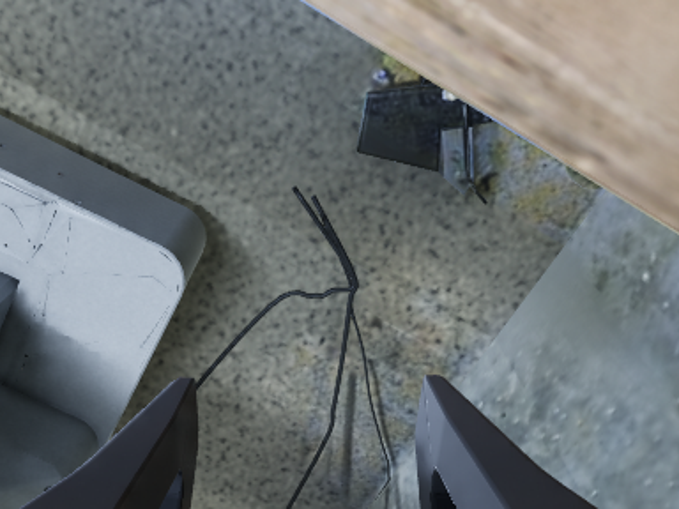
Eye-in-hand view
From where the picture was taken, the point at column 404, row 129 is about 102.3 cm away.
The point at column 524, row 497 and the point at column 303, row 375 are 113.7 cm apart.
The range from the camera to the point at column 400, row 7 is 18.5 cm.
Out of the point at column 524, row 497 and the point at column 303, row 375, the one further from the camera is the point at column 303, row 375.
